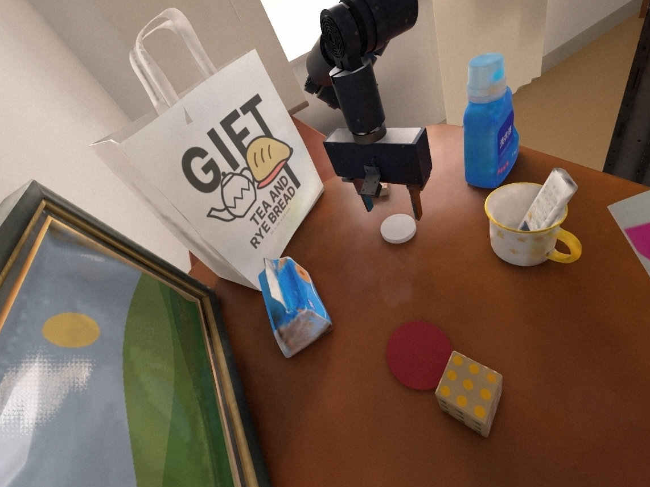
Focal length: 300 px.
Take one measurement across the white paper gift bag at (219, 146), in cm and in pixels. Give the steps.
Real size ~ 42.4 cm
Edges: (129, 56), (298, 226)
Size in pixels = sqrt((298 - 129)**2 + (226 - 56)**2) = 240 px
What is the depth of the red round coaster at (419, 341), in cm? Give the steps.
Real size ~ 9.1 cm
Edges: (404, 385), (430, 323)
Size in pixels = sqrt((430 - 404)**2 + (385 - 323)**2) = 67 px
Distance from the camera = focal length * real size / size in pixels = 300 * 9.1 / 67 = 40.7 cm
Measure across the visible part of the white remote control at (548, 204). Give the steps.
Real size ~ 4.4 cm
Edges: (536, 197), (561, 212)
Size in pixels = sqrt((561 - 536)**2 + (212 - 197)**2) = 29 px
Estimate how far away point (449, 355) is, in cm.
40.6
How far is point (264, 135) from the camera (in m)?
0.602
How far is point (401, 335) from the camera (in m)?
0.445
